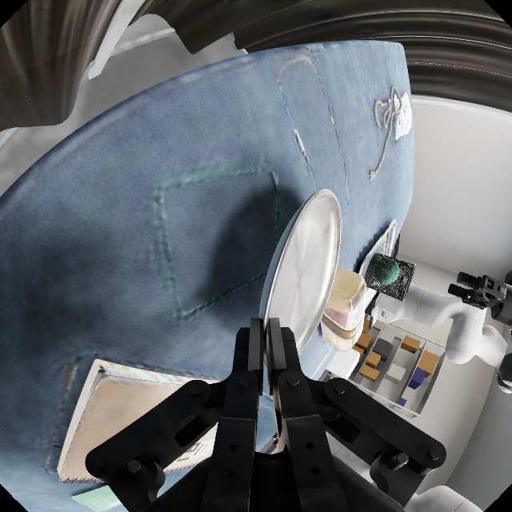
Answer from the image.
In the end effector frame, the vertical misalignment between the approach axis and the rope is 17 centimetres up.
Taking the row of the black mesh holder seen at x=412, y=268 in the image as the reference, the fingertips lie below it.
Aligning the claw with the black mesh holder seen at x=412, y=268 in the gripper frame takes 31 centimetres right and 10 centimetres down.
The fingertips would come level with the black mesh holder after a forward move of 27 centimetres.
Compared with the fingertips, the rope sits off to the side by 22 centimetres right.
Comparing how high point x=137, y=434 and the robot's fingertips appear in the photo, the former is lower.
